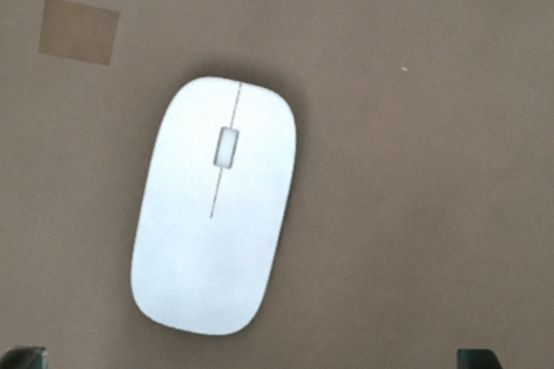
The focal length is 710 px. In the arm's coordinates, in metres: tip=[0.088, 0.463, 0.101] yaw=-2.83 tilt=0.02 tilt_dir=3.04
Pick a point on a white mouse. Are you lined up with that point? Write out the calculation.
White mouse: at (189, 252)
Going straight down, the gripper lands at: (271, 206)
Offset right in the picture ≈ -0.034 m
Offset up in the picture ≈ -0.018 m
Picture right, in the arm's axes = (cos(yaw), sin(yaw)) = (cos(-2.83), sin(-2.83)) = (-0.952, -0.307)
Picture up, in the arm's axes = (-sin(yaw), cos(yaw)) = (0.307, -0.952)
Move = offset right * picture right + offset up * picture up = -0.034 * (-0.952, -0.307) + (-0.018) * (0.307, -0.952) = (0.027, 0.028) m
New position = tip + move = (0.088, 0.463) + (0.027, 0.028) = (0.115, 0.491) m
Distance to move = sqrt(0.027^2 + 0.028^2) = 0.039 m
Lined up (within 0.02 m)? 0.039 >= 0.02, so no
